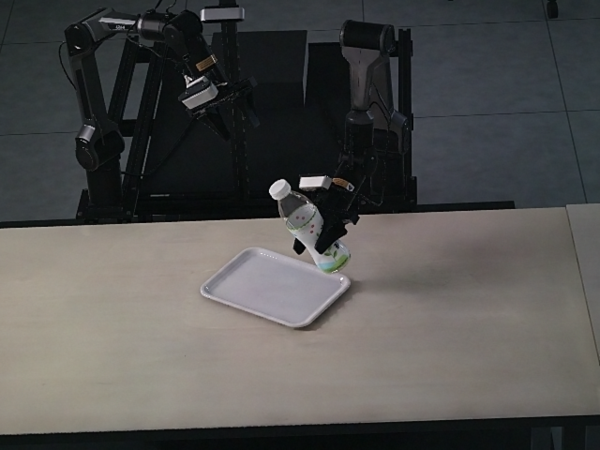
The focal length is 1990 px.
Measured from the camera, point (532, 331) is 3.8 m away.
Point (7, 242) has a depth from the camera of 4.2 m.
Depth comparison of point (262, 127) and the bottle at pixel (289, 205): the farther is point (262, 127).
